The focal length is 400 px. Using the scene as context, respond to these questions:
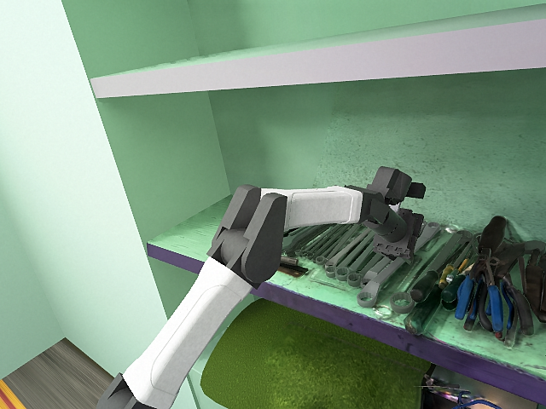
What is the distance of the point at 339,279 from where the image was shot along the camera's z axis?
87.9 centimetres

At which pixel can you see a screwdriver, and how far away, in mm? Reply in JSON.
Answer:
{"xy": [431, 279], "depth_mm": 763}

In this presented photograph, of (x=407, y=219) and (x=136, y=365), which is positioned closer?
(x=136, y=365)

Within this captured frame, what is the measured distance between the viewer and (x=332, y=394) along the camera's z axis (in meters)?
1.07

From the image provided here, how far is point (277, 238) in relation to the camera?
0.55m

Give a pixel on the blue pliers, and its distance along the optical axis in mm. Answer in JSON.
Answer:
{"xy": [464, 296], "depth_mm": 708}

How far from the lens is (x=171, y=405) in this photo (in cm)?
51.7

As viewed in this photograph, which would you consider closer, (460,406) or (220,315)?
(220,315)

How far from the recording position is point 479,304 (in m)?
0.71

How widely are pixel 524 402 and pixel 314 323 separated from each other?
603 mm

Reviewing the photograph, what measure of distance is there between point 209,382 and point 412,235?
80.2 cm

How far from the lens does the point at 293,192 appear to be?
23.67 inches

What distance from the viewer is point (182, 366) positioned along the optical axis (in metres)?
0.53

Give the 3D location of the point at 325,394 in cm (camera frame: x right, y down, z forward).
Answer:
(14.3, 51.7, 108.2)

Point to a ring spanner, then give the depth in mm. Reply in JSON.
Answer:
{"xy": [374, 283], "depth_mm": 817}

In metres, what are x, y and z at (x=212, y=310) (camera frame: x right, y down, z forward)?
(-0.082, 0.143, 0.535)

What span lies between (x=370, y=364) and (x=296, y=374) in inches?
8.52

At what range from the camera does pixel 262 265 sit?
1.792 feet

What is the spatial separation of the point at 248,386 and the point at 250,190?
819mm

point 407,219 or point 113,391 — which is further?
point 407,219
